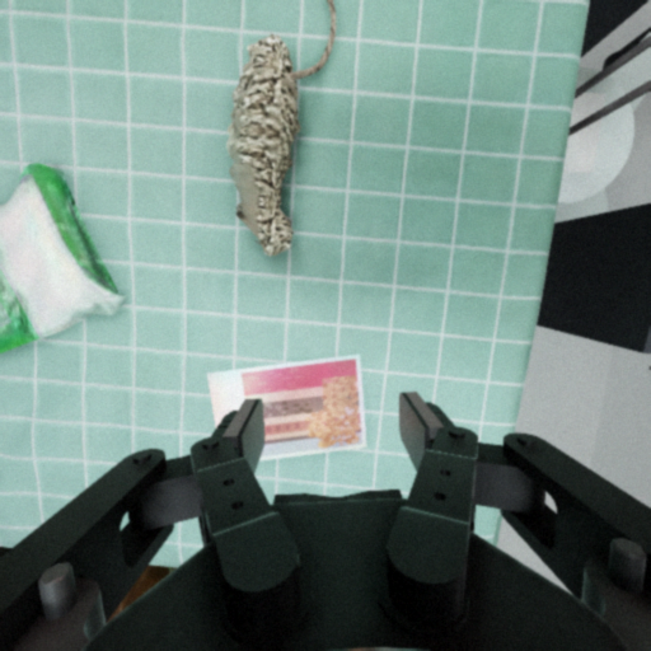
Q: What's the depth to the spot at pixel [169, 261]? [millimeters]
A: About 309 millimeters.
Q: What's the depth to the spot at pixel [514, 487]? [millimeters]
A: About 100 millimeters.
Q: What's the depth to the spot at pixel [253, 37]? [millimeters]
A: About 281 millimeters.
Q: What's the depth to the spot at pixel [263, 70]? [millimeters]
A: About 240 millimeters.
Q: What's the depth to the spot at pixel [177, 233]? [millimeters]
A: About 305 millimeters.
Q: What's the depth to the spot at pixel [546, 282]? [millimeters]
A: About 475 millimeters.
